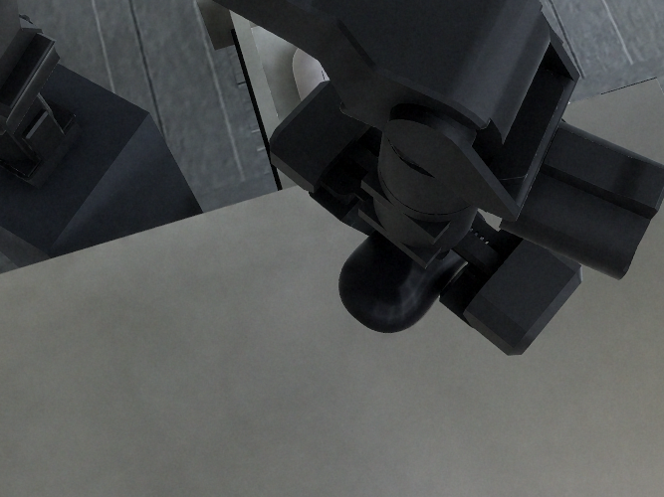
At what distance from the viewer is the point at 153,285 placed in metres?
0.770

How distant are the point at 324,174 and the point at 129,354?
259mm

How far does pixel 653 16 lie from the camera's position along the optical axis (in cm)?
166.1

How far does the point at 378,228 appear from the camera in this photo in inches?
21.95

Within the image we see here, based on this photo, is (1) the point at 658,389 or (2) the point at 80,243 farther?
(2) the point at 80,243

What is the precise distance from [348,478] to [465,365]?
115 millimetres

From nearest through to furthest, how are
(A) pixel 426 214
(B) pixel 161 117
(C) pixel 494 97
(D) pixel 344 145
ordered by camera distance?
(C) pixel 494 97 → (A) pixel 426 214 → (D) pixel 344 145 → (B) pixel 161 117

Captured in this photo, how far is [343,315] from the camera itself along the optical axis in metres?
0.749

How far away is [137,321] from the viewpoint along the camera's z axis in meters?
0.761

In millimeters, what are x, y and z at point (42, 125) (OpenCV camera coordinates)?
(-215, -91, 761)

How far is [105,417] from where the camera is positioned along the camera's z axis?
2.419ft

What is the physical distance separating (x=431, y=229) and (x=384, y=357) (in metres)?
0.243

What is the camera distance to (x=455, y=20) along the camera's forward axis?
0.392 m

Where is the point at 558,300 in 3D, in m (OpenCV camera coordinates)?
(0.122, 0.028, 0.547)

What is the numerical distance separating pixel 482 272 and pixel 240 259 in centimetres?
25.4

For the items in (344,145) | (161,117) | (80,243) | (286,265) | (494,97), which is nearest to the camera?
(494,97)

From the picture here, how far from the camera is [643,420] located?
0.703 metres

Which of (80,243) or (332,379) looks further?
(80,243)

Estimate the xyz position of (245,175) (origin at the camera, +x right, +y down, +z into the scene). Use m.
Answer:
(-0.138, -0.116, 1.626)

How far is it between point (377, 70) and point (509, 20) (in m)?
0.056

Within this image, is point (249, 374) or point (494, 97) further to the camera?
point (249, 374)

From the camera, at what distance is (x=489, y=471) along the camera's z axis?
0.700 metres

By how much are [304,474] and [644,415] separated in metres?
0.240
